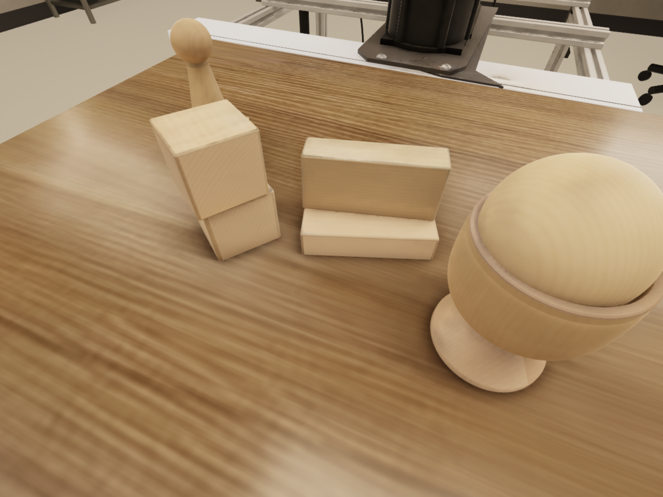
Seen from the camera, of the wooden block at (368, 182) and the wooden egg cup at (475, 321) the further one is the wooden block.
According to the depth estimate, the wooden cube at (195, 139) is 11.6cm from the camera.
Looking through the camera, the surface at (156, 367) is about 12.3cm away.
